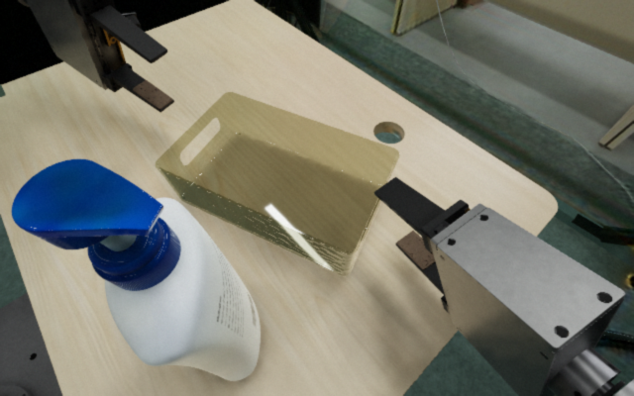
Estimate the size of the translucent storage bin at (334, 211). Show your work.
True span ≈ 27.3 cm
Edge pixels: (186, 131), (375, 215)
Span in the image = sqrt((375 - 186)^2 + (215 - 131)^2) = 207 px
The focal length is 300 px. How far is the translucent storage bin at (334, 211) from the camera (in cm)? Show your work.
Distance = focal length * true span / span in the image = 300 * 27.3 / 207 = 39.6 cm
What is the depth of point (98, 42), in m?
0.370
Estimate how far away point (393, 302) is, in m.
0.347
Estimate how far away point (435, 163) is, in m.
0.458
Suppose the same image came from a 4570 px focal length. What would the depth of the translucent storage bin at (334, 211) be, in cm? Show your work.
Distance = focal length * true span / span in the image = 4570 * 27.3 / 207 = 602.7 cm
